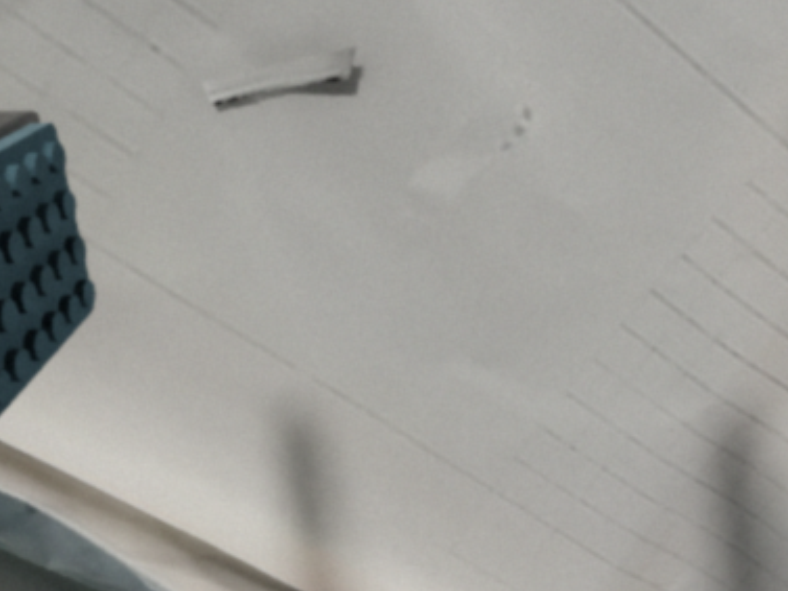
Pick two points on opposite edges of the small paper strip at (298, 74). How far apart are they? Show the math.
Actual size ≈ 2.8 cm
Edges: (207, 95), (353, 62)
Size in pixels = √((353 - 207)² + (95 - 62)²) = 150 px
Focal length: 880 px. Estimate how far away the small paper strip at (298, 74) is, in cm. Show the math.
Distance = focal length · actual size / size in pixels = 880 · 2.8 / 150 = 16.4 cm
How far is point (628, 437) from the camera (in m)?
0.203
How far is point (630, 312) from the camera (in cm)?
19.0
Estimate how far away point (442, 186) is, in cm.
17.6
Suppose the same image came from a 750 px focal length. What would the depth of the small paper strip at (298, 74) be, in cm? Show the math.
Distance = focal length · actual size / size in pixels = 750 · 2.8 / 150 = 14.0 cm
